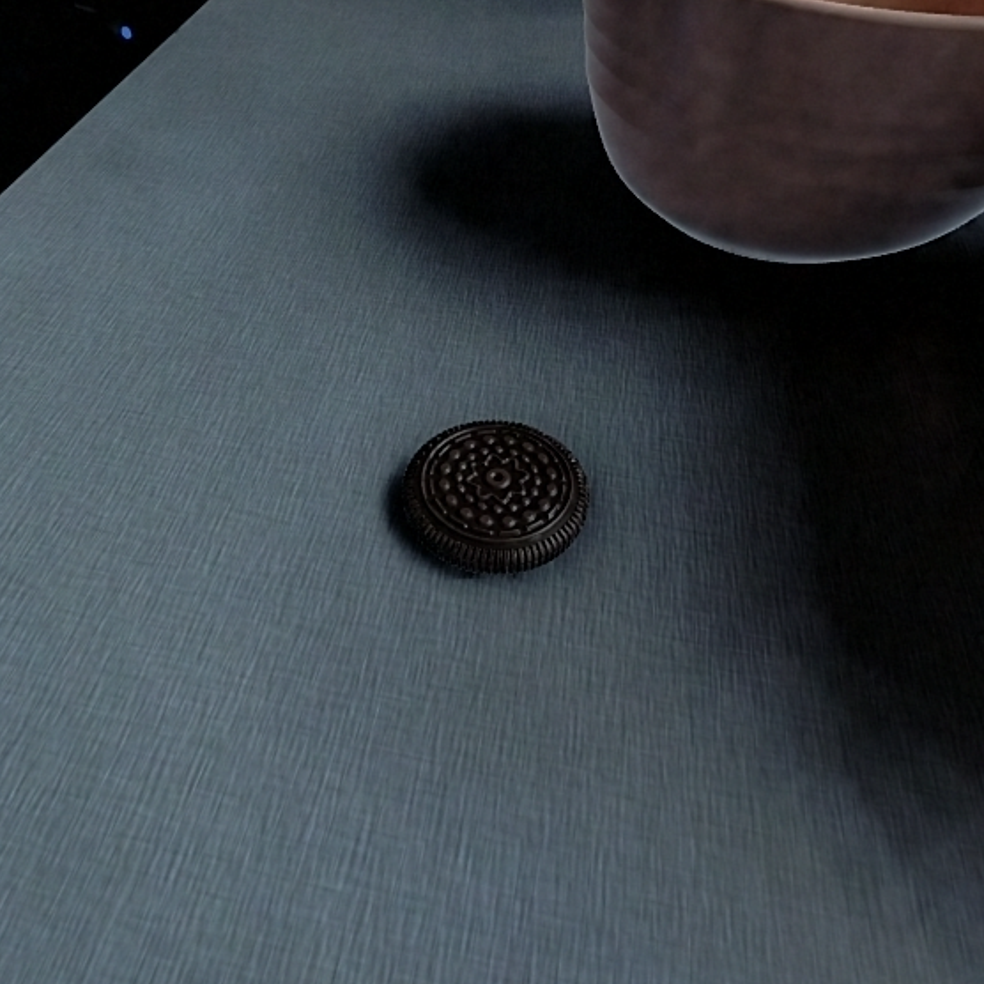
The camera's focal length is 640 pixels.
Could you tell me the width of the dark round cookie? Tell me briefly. roughly 4.3cm
